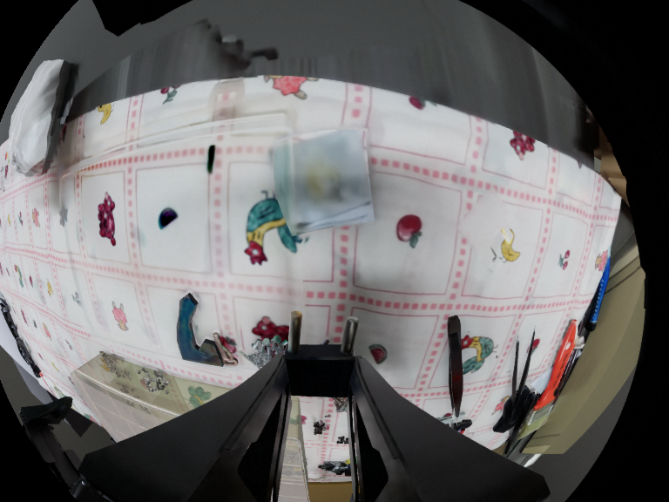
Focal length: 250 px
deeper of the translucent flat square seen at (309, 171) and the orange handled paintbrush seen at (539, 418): the orange handled paintbrush
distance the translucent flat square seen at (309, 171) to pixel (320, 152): 0.5 inches
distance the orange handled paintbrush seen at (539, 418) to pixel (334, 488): 38.7 inches
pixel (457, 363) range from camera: 6.0 inches
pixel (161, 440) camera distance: 1.1 inches
